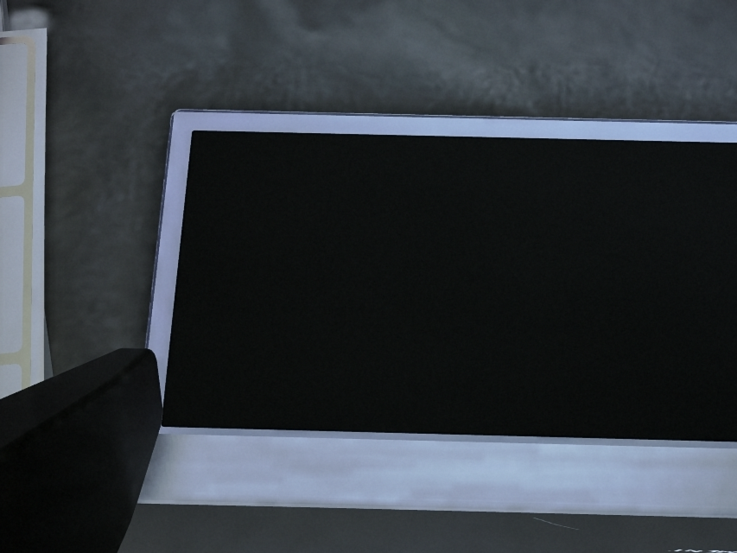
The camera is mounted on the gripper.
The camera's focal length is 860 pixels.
Tell me how the hand must move, in its own frame, to be at pixel (x=596, y=63).
1) 4 cm left, 1 cm up, 18 cm forward
2) 4 cm right, 1 cm up, 18 cm forward

2

Tell me how the hand must move, in its own frame, to be at pixel (x=147, y=101).
1) 10 cm left, 0 cm up, 17 cm forward
2) 10 cm right, 0 cm up, 17 cm forward

1

So if I just push forward from here, do I pass within 2 cm of pixel (x=405, y=340)?
1) Yes
2) No

2

Pixel (x=405, y=340) — depth?
1) 12 cm
2) 5 cm
3) 24 cm

3

